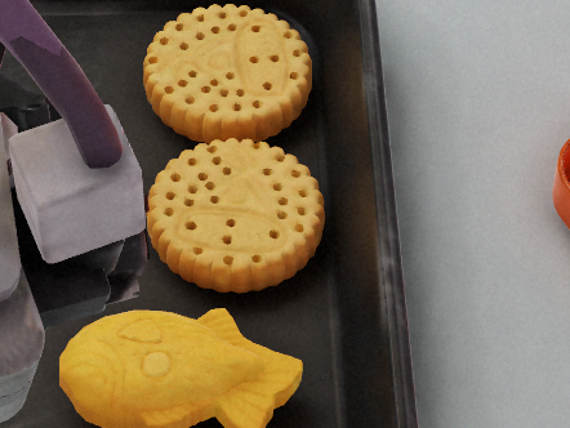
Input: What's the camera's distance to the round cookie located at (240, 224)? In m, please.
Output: 0.615 m
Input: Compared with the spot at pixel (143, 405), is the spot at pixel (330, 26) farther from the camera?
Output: yes
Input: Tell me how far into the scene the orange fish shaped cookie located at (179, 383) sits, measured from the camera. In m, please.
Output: 0.574 m
